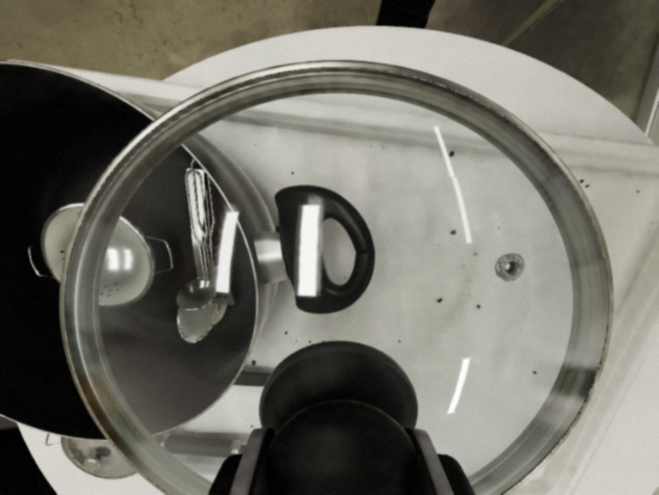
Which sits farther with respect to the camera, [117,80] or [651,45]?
[651,45]

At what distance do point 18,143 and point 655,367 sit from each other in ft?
2.264

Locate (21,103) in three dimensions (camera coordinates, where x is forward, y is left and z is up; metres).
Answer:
(0.150, 0.199, 0.093)

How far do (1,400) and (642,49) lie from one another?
168.5 centimetres

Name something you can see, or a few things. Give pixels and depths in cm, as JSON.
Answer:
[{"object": "glass lid", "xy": [411, 281], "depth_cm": 7.7}]

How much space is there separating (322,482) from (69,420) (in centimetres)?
24.7

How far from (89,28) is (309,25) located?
2.436 feet

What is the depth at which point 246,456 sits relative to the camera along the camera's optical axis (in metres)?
0.065

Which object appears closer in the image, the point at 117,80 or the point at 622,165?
the point at 117,80

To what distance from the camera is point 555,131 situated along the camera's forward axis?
22.2 cm

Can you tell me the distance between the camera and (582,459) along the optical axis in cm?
28.7

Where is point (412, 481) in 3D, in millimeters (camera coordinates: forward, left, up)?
(64, -23, -64)

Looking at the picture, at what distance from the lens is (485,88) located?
0.213 m

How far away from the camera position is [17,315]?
0.673ft

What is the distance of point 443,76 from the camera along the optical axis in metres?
0.211

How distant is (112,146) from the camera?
8.42 inches

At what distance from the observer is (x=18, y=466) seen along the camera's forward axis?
656 millimetres

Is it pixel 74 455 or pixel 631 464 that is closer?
pixel 74 455
